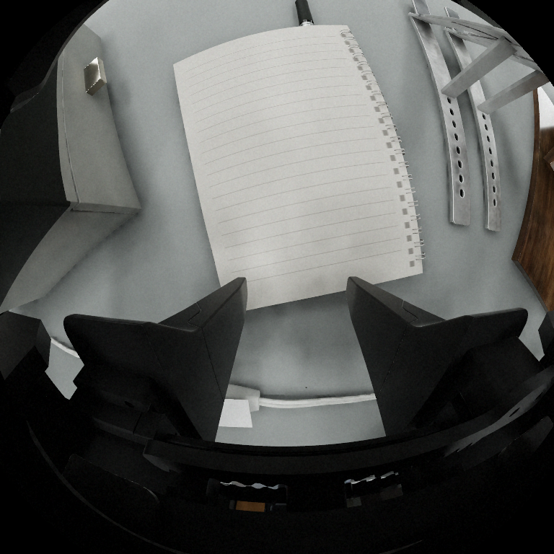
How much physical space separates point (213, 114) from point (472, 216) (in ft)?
0.683

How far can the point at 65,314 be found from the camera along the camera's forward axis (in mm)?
165

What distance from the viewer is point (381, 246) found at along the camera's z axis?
0.129m

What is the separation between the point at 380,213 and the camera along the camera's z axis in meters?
0.125

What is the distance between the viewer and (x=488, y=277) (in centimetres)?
14.6

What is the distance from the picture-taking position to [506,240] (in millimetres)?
139

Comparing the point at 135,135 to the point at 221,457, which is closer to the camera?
the point at 221,457

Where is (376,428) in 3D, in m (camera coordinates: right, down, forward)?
(0.097, 0.148, 0.179)

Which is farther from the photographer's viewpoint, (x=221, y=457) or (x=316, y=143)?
(x=316, y=143)

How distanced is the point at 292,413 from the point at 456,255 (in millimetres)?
188

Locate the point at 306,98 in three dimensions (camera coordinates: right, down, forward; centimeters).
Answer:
(1.8, -10.7, 10.9)

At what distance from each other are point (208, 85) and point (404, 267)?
175mm

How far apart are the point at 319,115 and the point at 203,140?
2.89 inches

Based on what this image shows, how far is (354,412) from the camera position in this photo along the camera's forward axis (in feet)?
0.570

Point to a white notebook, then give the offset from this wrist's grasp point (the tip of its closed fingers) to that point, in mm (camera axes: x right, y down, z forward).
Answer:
(301, 205), offset (4, -45, 16)

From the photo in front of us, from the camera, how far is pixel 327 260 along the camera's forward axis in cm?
13.4

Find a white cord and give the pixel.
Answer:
(306,404)

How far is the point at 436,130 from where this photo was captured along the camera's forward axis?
0.125 m

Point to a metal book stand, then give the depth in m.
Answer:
(441,84), 0.109 m
